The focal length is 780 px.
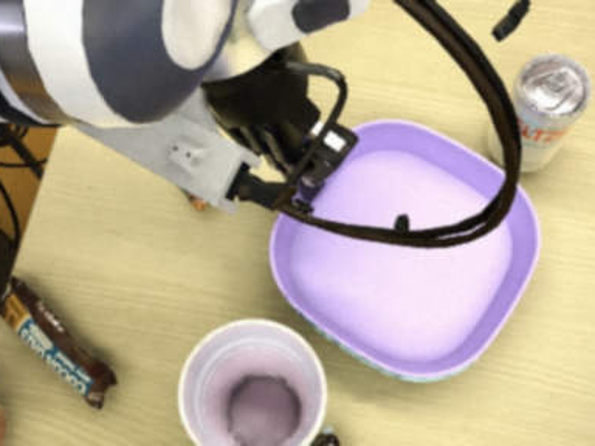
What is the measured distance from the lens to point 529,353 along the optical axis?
62.2 centimetres

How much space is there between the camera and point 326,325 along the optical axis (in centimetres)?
57.3

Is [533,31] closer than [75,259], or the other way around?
[75,259]

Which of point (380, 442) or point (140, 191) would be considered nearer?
point (380, 442)

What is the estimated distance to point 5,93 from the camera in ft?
1.103

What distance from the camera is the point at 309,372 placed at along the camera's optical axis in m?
0.520

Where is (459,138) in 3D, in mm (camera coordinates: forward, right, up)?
(684, 141, 74)

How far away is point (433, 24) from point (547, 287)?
0.424m

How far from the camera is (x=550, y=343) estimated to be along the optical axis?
624 millimetres

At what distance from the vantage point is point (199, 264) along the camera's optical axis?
0.649 meters

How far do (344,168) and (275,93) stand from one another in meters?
0.173

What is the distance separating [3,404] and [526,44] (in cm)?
54.4

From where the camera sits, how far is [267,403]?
59.6 cm

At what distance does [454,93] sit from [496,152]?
0.241 feet

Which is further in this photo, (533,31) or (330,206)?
(533,31)

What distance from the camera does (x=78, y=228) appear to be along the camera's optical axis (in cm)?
66.0

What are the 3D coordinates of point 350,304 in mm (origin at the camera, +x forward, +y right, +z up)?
(601, 41, -62)
